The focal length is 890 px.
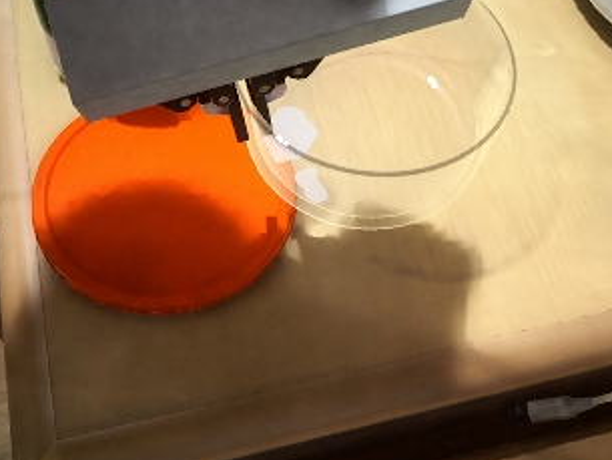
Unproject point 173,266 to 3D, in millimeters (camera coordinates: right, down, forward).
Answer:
(-76, 21, 519)

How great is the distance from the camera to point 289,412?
1.604 feet

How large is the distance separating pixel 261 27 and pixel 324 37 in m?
0.02

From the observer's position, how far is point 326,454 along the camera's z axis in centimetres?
60.5

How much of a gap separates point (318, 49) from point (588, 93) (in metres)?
0.37

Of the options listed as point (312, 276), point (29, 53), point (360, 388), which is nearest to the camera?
point (360, 388)

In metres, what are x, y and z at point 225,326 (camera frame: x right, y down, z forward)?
(-0.045, 0.054, 0.511)

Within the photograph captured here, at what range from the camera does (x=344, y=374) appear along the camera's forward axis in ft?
1.64

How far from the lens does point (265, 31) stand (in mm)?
281

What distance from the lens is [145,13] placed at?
0.922 feet

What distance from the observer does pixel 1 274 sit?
532 mm

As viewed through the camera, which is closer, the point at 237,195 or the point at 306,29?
the point at 306,29

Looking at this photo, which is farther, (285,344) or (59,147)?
(59,147)

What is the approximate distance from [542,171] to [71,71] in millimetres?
371

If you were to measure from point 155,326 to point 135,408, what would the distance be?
0.05 m

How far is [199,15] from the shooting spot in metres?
0.28

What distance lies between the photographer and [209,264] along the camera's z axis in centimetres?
52.1

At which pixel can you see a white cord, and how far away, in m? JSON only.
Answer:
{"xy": [548, 408], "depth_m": 0.559}
